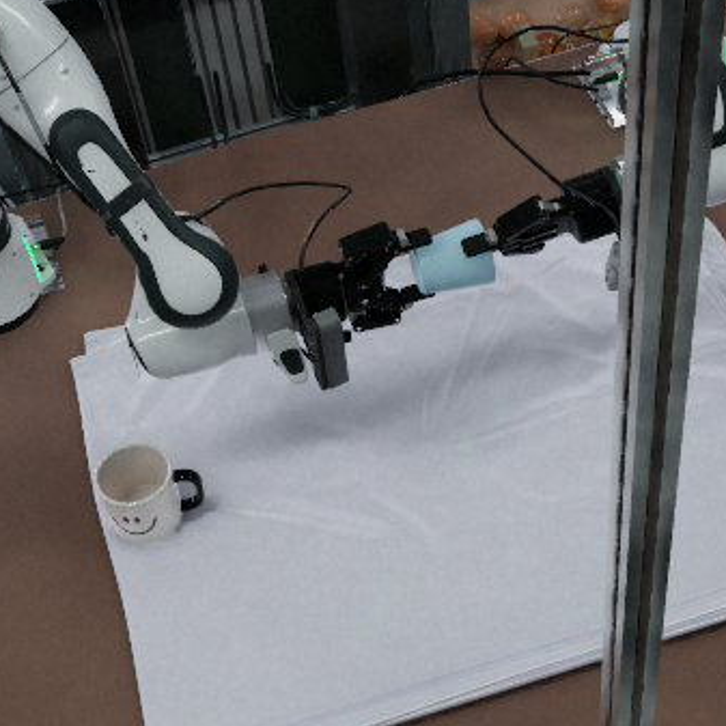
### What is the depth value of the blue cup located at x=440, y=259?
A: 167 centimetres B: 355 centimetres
A

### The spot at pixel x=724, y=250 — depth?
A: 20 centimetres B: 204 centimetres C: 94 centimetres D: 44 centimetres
B

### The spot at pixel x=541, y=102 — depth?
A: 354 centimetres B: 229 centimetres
B

